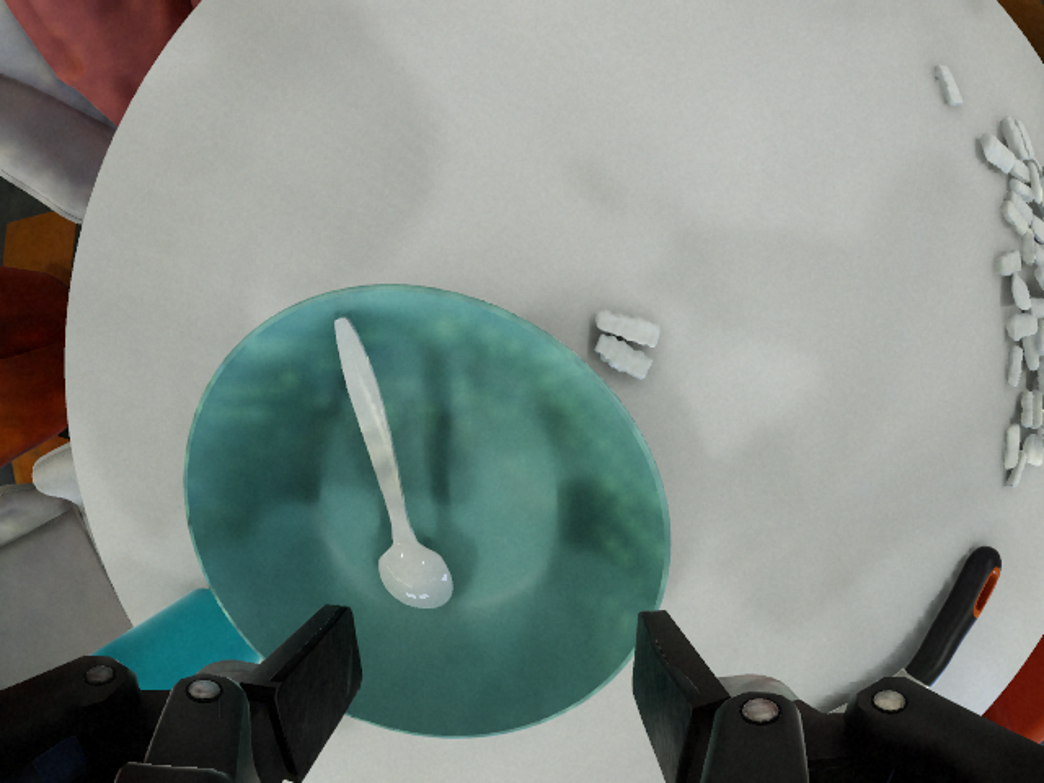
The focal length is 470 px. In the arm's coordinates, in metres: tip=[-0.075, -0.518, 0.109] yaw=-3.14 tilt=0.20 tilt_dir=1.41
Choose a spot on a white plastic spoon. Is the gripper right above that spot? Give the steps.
White plastic spoon: at (415, 571)
Going straight down, the gripper lands at: (514, 482)
Error right in the image: about -0.039 m
Error up in the image: about -0.030 m
Image right, in the arm's axes = (cos(yaw), sin(yaw)) = (cos(-3.14), sin(-3.14)) = (-1.000, -0.002)
Image up, in the arm's axes = (-sin(yaw), cos(yaw)) = (0.002, -1.000)
Move = error right * image right + error up * image up = -0.039 * (-1.000, -0.002) + (-0.030) * (0.002, -1.000) = (0.039, 0.030) m
New position = tip + move = (-0.075, -0.518) + (0.039, 0.030) = (-0.036, -0.488) m
Distance to move = sqrt(0.039^2 + 0.030^2) = 0.049 m
Lined up (within 0.02 m)? 0.049 >= 0.02, so no
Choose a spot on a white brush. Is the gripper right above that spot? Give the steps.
White brush: at (966, 586)
Going straight down, the gripper lands at: (514, 482)
Error right in the image: about 0.298 m
Error up in the image: about -0.086 m
Image right, in the arm's axes = (cos(yaw), sin(yaw)) = (cos(-3.14), sin(-3.14)) = (-1.000, -0.002)
Image up, in the arm's axes = (-sin(yaw), cos(yaw)) = (0.002, -1.000)
Move = error right * image right + error up * image up = 0.298 * (-1.000, -0.002) + (-0.086) * (0.002, -1.000) = (-0.298, 0.085) m
New position = tip + move = (-0.075, -0.518) + (-0.298, 0.085) = (-0.373, -0.433) m
Distance to move = sqrt((-0.298)^2 + 0.085^2) = 0.310 m
Lined up (within 0.02 m)? 0.310 >= 0.02, so no
